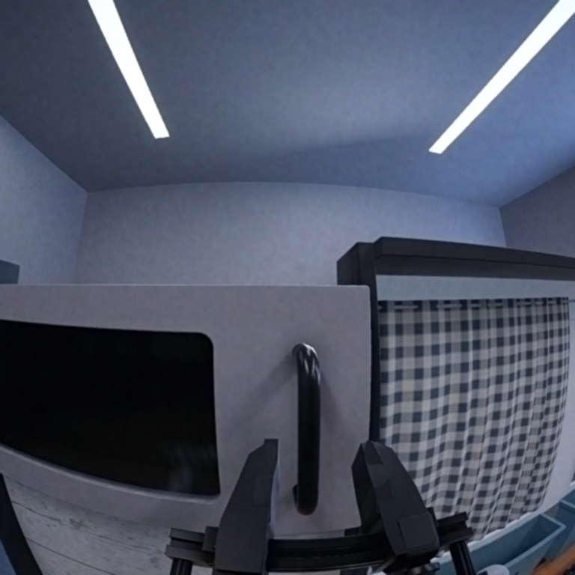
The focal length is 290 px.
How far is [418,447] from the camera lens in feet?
0.64

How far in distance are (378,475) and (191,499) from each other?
115mm

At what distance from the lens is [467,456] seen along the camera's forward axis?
0.20m

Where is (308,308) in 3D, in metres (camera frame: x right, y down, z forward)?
(0.010, 0.011, 0.147)

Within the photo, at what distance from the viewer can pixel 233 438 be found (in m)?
0.13

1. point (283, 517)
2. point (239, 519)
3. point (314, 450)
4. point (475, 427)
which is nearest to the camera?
point (239, 519)

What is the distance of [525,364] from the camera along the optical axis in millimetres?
216

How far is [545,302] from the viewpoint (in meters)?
0.22

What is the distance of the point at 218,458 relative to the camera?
0.13 meters

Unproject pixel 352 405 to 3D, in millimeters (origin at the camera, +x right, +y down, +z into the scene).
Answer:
(34, 62, 141)

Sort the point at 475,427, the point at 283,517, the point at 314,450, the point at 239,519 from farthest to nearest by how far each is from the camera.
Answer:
the point at 475,427 → the point at 283,517 → the point at 314,450 → the point at 239,519

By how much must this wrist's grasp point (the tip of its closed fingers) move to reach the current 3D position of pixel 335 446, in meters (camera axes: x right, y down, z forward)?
(0.014, 0.018, 0.037)

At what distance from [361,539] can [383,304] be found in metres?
0.17

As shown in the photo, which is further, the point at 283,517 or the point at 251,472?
the point at 283,517

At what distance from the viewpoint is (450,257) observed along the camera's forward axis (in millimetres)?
169

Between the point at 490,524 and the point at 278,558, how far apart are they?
32.9 cm

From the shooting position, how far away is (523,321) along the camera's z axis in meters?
0.22

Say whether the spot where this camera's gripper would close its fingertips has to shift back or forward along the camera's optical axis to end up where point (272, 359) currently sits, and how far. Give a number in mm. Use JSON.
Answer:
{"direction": "forward", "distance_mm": 42}

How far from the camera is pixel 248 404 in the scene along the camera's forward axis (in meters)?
0.14

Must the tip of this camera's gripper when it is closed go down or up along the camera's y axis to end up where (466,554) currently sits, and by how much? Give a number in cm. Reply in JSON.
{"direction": "down", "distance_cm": 1.8}

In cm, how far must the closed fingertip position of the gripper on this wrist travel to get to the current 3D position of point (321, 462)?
4.5

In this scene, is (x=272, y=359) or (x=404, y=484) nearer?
(x=404, y=484)

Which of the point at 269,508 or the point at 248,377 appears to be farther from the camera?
the point at 248,377

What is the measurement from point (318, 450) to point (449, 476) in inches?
7.42

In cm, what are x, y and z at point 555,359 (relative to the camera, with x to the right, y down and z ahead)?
(29.8, 8.0, 21.8)

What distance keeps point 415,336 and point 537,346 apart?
0.16 meters

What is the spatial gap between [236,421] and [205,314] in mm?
58
